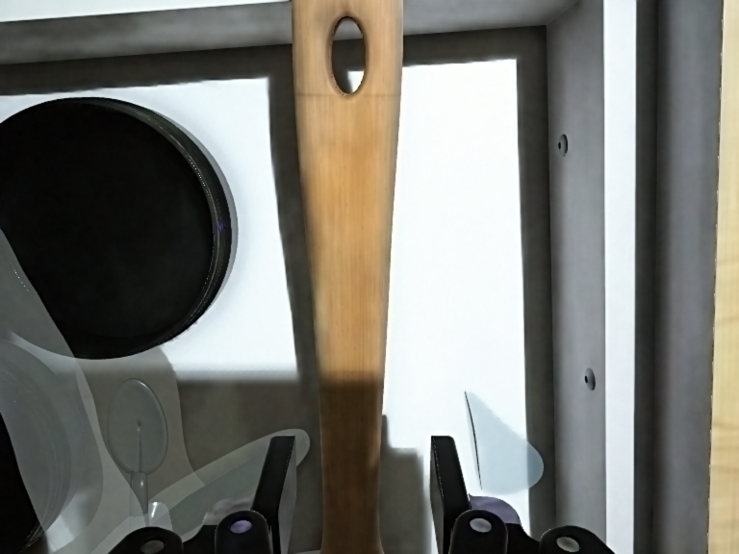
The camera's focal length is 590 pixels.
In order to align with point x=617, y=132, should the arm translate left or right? right
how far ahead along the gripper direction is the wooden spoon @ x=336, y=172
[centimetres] 1 cm
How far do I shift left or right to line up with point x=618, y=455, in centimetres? right by 8 cm
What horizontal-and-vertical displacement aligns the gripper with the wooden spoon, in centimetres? left by 1 cm, then up by 9 cm
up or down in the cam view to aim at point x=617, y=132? up
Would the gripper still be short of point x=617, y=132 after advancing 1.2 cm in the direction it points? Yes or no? yes
